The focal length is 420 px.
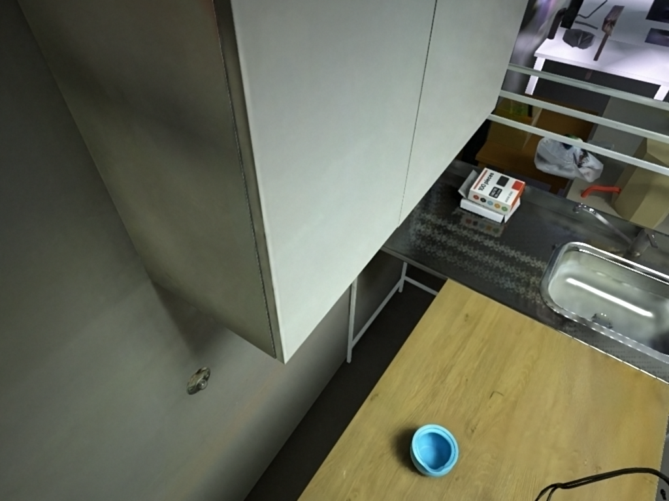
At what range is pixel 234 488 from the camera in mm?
1592

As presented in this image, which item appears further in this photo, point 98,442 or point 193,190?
point 98,442

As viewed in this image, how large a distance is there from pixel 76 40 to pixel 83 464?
776 millimetres

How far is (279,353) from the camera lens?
63.6 centimetres

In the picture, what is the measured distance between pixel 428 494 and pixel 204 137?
3.000 ft

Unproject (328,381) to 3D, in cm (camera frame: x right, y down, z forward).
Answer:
(-3.1, 64.7, 209.3)

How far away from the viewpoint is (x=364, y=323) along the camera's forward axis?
7.335ft

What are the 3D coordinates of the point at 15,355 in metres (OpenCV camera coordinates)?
(-0.456, 0.150, 0.605)

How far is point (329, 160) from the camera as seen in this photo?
1.646 ft

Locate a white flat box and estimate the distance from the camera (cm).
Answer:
(485,211), 159.4 cm

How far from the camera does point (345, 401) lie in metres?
2.036

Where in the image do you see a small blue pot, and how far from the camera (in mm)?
[438, 458], 997 mm

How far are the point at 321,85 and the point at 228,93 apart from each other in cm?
11.2

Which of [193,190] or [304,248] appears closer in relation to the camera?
[193,190]

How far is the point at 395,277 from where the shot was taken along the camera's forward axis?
7.882 ft

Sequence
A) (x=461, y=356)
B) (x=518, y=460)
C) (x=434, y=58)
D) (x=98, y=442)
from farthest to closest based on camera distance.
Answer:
(x=461, y=356), (x=518, y=460), (x=98, y=442), (x=434, y=58)

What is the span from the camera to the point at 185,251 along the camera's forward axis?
1.963 ft

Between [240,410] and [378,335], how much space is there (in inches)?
42.95

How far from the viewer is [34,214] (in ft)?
1.795
